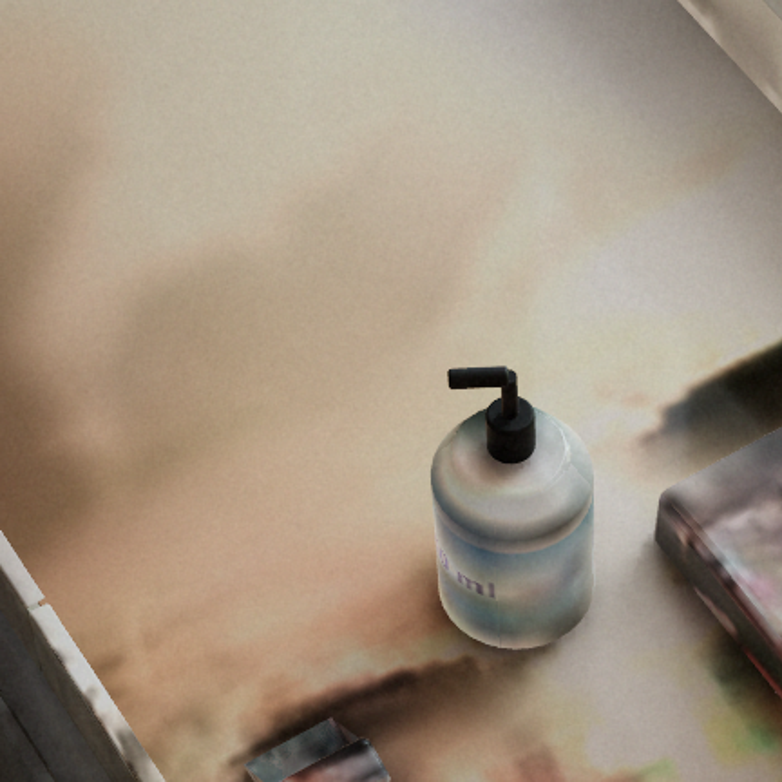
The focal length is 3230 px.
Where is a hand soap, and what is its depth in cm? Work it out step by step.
Position in the image: (504, 518)
Edges: (432, 508), (593, 506)
Span in the image = √((593 − 432)² + (508 − 506)²) = 161 px
Physical span ≈ 7.9 cm
Depth = focal length × physical span / span in the image = 3230 × 7.9 / 161 = 158.5 cm
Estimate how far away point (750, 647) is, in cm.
162.7
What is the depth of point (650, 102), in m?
1.874
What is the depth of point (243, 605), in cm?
164.6
